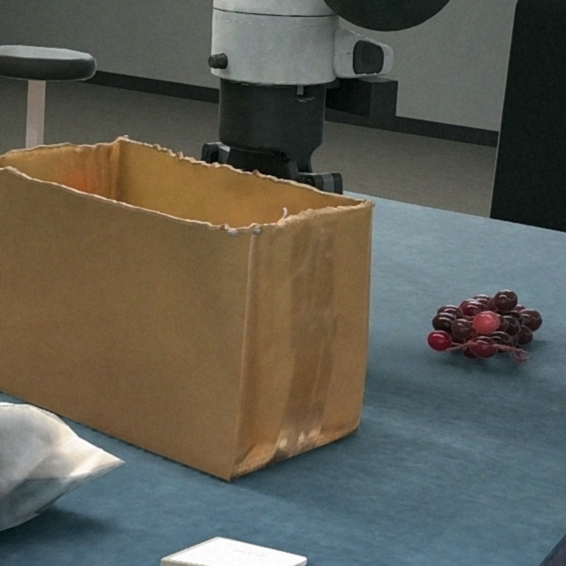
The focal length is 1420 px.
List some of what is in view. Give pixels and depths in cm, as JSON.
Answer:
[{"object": "brown cardboard box", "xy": [248, 340], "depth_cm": 81.9}, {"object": "dark red grapes", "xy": [483, 317], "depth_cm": 108.1}]

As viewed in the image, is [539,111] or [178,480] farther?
[539,111]

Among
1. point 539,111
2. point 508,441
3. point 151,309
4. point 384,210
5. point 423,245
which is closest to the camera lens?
point 151,309

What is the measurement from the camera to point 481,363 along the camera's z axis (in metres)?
1.107

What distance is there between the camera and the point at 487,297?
118.4cm

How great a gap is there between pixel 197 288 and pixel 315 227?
81 millimetres

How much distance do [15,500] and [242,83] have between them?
36.1 centimetres

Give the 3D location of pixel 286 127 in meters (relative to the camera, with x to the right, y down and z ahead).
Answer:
(0.003, -0.106, 0.973)

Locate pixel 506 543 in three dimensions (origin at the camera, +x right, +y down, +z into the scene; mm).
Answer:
(124, 145, 791)

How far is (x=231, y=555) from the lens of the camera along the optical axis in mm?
717

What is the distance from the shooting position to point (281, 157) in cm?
98.7

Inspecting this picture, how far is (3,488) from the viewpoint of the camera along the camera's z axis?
710 mm

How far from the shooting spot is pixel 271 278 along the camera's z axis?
82.2 centimetres

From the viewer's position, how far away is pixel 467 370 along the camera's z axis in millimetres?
1086

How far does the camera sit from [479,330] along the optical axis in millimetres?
1083

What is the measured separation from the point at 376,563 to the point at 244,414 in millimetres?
129

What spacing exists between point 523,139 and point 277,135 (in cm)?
141.8

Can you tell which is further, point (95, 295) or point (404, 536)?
point (95, 295)
